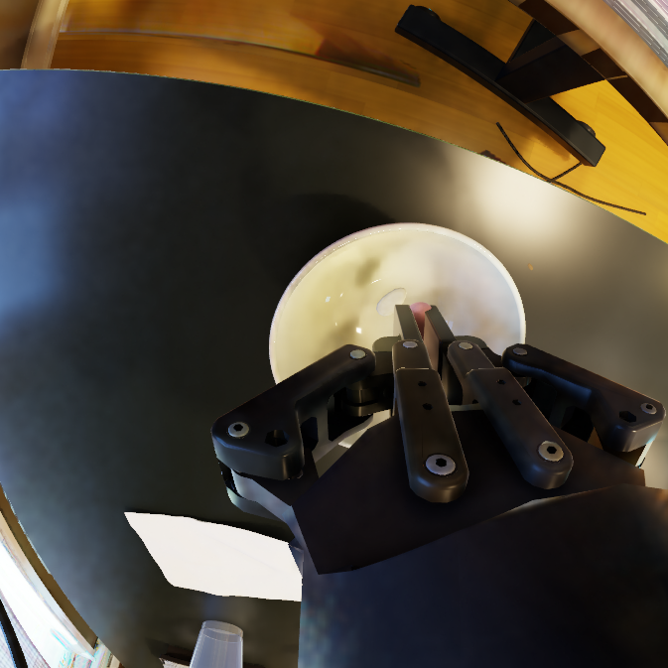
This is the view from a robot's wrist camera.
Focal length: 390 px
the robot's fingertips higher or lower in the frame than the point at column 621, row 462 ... higher
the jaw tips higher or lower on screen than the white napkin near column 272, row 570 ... higher
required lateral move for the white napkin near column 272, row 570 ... left
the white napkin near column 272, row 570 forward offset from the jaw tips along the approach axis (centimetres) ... 5
